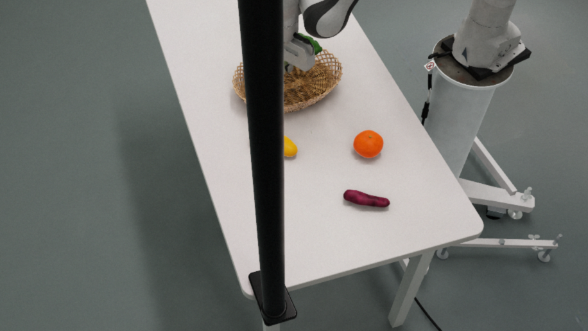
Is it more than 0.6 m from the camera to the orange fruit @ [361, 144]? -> yes
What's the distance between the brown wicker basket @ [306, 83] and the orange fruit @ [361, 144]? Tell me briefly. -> Around 0.29 m, point to point.
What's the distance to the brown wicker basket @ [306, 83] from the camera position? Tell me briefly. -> I'd say 1.58 m.
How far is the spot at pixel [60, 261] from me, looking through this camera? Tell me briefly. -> I'd say 2.08 m.
